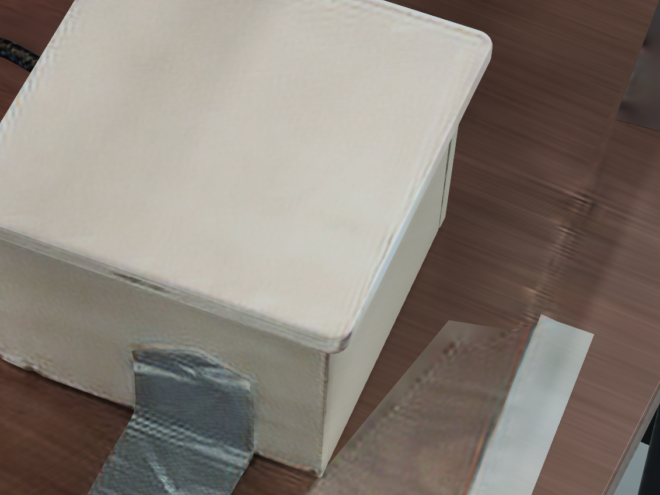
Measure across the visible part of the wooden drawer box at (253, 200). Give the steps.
Physical size ≈ 17.6 cm
Edges: (7, 110), (422, 262)
Apparent size = sqrt((422 - 7)^2 + (262 - 110)^2) = 442 px
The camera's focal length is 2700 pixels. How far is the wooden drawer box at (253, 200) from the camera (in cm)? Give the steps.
Depth = focal length * physical size / apparent size = 2700 * 17.6 / 442 = 107.5 cm
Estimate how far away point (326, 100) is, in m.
1.00
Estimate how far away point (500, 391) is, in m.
1.05
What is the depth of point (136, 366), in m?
1.01
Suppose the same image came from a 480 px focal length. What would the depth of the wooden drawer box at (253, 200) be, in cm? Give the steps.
Depth = focal length * physical size / apparent size = 480 * 17.6 / 442 = 19.1 cm
